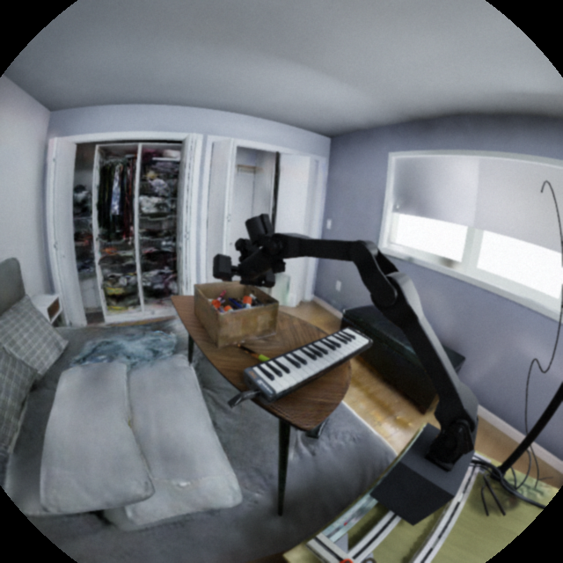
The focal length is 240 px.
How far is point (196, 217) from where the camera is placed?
7.908 ft

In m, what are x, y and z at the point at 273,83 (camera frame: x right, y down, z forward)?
(-0.069, -1.639, 1.503)

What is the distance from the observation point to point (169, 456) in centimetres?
52.0

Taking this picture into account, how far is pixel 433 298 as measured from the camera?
186.1 centimetres

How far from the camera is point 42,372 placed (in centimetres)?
73.7

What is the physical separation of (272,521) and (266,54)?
7.736 feet

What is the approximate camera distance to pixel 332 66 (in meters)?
1.161

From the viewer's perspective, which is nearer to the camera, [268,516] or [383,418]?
[268,516]

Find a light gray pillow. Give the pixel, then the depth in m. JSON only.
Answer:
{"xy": [83, 436], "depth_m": 0.396}

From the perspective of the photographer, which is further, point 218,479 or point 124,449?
point 218,479

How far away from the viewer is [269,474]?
2.106 ft

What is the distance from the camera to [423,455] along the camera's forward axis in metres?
0.317

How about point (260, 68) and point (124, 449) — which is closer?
point (124, 449)

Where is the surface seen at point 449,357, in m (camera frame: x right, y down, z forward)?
(1.330, 0.601, 1.500)

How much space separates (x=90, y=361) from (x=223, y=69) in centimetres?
216.4

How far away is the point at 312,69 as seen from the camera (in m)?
1.245

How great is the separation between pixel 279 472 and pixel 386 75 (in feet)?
7.195

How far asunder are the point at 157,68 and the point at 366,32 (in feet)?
4.773
